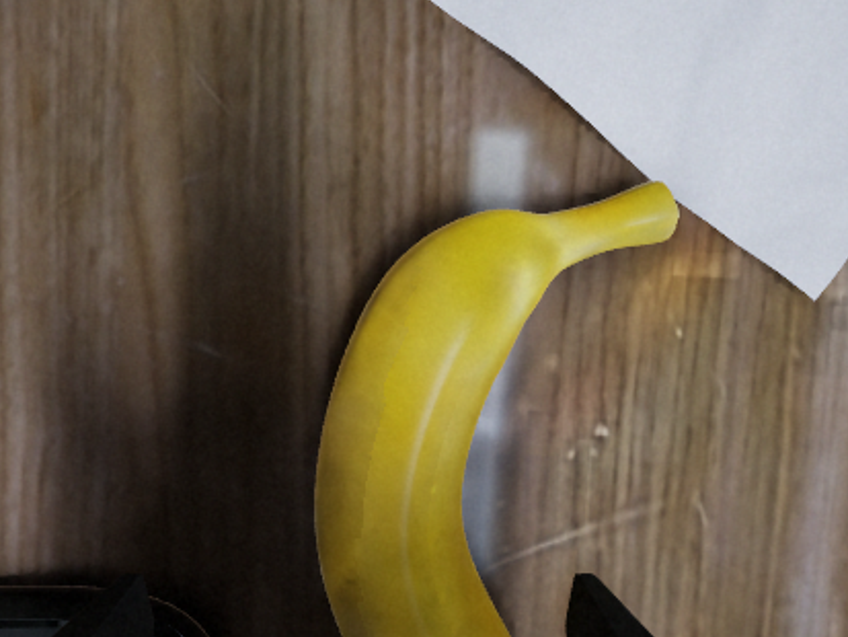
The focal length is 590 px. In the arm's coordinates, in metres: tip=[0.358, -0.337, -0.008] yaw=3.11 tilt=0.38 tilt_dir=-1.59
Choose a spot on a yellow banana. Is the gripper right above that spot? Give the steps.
Yellow banana: pixel (397, 446)
Where the gripper would land: (366, 525)
Error right in the image ≈ 0.006 m
Error up in the image ≈ 0.017 m
Image right, in the arm's axes = (cos(yaw), sin(yaw)) = (cos(3.11), sin(3.11)) = (-1.000, 0.032)
Image up, in the arm's axes = (-sin(yaw), cos(yaw)) = (-0.032, -1.000)
Move = error right · image right + error up · image up = 0.006 · (-1.000, 0.032) + 0.017 · (-0.032, -1.000) = (-0.007, -0.017) m
Goal = tip + move = (0.358, -0.337) + (-0.007, -0.017) = (0.351, -0.354) m
Length of the move = √((-0.007)² + (-0.017)²) = 0.018 m
Lined up (within 0.02 m)? 0.018 < 0.02, so yes
